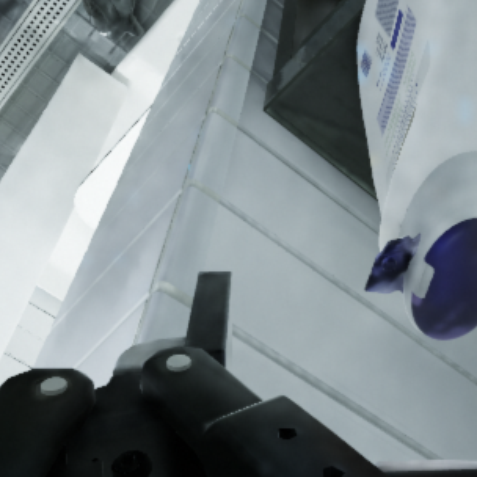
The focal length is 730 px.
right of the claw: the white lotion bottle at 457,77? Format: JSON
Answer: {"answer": true}
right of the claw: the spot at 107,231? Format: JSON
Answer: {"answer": false}
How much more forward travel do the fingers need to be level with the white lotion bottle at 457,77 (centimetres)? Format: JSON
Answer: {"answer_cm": 8.8}
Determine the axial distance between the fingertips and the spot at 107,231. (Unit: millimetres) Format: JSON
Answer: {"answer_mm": 274}
